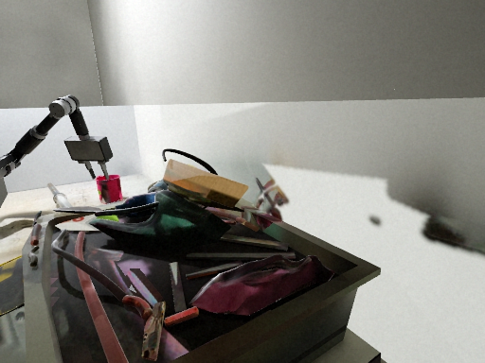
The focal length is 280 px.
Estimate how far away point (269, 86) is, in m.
0.613
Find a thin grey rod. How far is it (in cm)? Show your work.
Pixel: (215, 255)
Endpoints: (185, 256), (295, 256)
Size in pixels = 295 - 185 = 110 px
Actual size ~ 21.2 cm
Depth = focal length * actual size / size in pixels = 280 * 21.2 / 110 = 54.0 cm
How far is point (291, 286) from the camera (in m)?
0.435
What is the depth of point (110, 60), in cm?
205.2
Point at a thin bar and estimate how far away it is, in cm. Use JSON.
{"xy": [283, 246], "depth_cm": 57.6}
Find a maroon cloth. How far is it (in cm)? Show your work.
Pixel: (280, 276)
Endpoints: (200, 308), (319, 259)
Size in pixels = sqrt((319 - 200)**2 + (308 - 259)**2) = 129 px
Actual size ~ 20.7 cm
Depth = focal length * actual size / size in pixels = 280 * 20.7 / 129 = 44.9 cm
